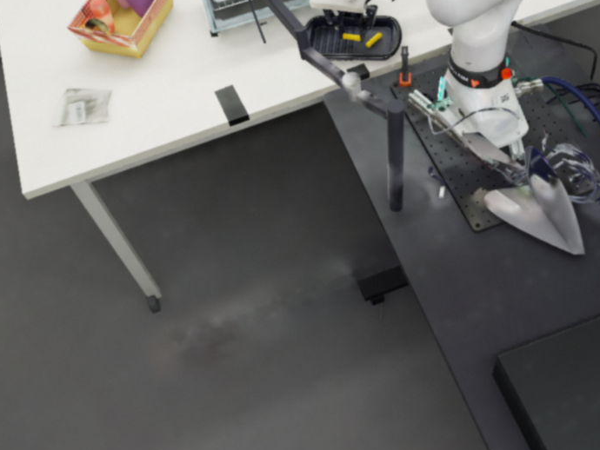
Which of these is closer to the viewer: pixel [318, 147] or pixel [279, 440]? pixel [279, 440]
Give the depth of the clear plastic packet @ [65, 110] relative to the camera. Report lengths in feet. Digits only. 5.8
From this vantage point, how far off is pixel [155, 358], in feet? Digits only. 7.2
